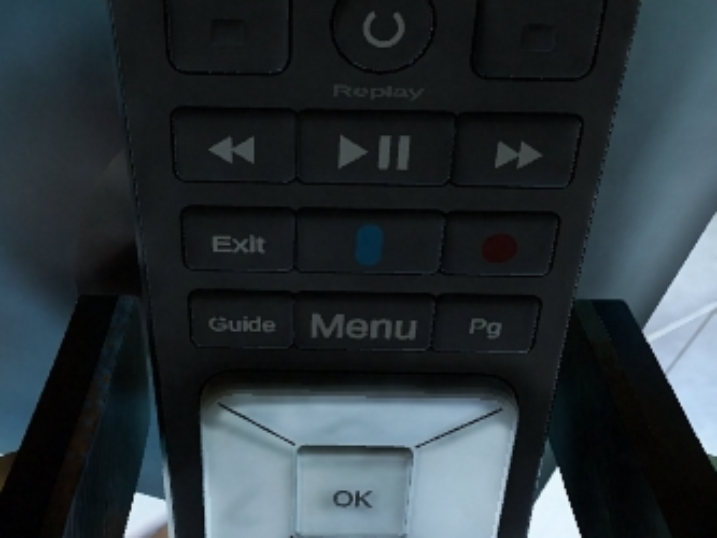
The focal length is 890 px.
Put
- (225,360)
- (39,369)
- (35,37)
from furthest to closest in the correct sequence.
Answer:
(39,369)
(35,37)
(225,360)

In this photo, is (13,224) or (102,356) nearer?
(102,356)

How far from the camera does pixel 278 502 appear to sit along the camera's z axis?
0.104 m

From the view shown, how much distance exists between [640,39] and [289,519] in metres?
0.081

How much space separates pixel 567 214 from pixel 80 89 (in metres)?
0.080

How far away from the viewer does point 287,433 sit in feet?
0.320

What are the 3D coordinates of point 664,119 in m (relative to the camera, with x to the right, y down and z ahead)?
(0.045, -0.022, 0.134)

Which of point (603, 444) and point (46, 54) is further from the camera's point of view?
point (46, 54)

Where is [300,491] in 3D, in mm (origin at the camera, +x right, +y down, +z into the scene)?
(-7, 25, 103)

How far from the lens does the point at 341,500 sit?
0.340 ft

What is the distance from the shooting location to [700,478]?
89mm

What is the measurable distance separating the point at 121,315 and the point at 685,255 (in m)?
0.091

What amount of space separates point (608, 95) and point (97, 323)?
62 millimetres

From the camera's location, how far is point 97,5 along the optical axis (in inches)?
4.84

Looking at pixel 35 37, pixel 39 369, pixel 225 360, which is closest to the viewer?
pixel 225 360

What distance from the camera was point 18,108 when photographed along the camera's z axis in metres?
0.132

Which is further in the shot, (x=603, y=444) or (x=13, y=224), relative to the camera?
(x=13, y=224)

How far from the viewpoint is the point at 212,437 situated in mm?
95

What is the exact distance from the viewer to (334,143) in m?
0.078

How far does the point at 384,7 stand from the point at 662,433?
5.2 cm

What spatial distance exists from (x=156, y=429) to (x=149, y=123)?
0.336ft

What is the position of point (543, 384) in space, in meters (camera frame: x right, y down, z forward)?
(0.019, 0.012, 0.096)

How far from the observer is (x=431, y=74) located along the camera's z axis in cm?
7.6
